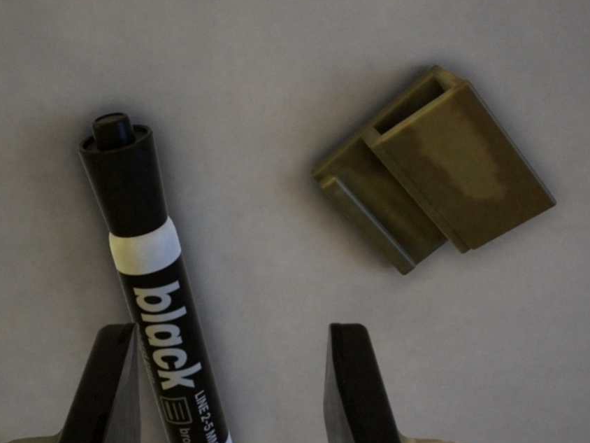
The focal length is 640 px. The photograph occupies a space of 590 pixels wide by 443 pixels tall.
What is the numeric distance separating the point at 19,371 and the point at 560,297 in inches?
6.52

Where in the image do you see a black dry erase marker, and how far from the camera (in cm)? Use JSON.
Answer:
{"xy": [159, 301], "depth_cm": 16.1}

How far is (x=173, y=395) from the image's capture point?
175 millimetres

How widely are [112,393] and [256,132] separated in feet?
0.283

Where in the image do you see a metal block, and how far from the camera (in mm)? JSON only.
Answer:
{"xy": [468, 180], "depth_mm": 162}

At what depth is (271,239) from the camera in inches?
7.06

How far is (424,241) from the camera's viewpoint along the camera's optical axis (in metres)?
0.183

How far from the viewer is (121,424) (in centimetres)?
9.9

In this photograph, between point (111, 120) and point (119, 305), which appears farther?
point (119, 305)

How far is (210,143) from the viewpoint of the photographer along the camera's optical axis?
0.164 meters

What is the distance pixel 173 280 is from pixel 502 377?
0.119 m

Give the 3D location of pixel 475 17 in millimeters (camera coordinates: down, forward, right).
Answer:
(-51, 163, 44)

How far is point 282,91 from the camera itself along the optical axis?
16.2 cm

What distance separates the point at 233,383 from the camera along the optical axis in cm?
19.9

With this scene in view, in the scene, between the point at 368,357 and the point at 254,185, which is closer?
the point at 368,357

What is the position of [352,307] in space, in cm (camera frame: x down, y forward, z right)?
(2.6, 19.4, 1.7)

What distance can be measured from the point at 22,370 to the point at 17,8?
103 mm

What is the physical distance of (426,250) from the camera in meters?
0.184

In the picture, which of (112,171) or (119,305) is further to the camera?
(119,305)
